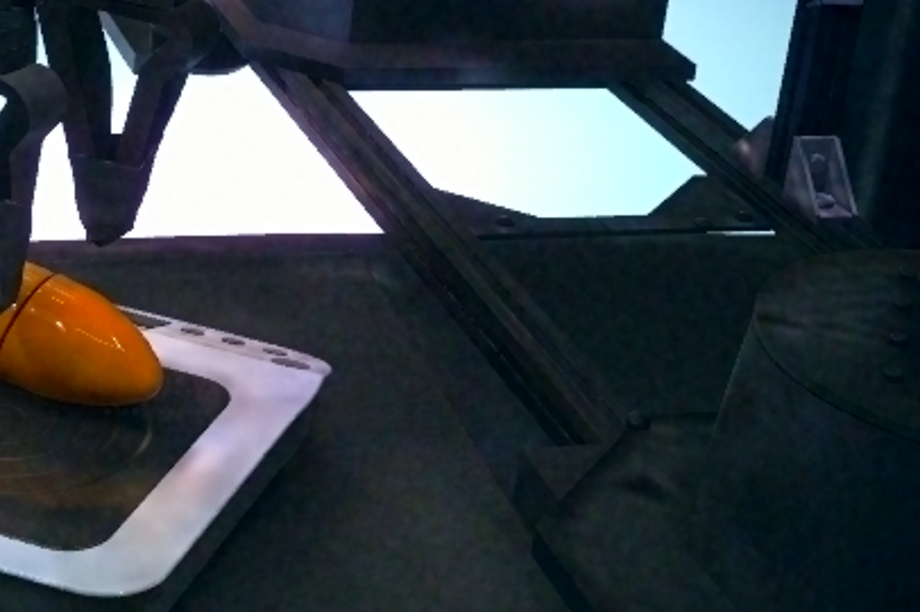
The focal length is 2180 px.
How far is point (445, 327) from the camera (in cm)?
81.1
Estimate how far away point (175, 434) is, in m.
0.644
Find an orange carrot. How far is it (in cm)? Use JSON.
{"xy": [75, 325], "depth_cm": 63.6}
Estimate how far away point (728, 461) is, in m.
0.586
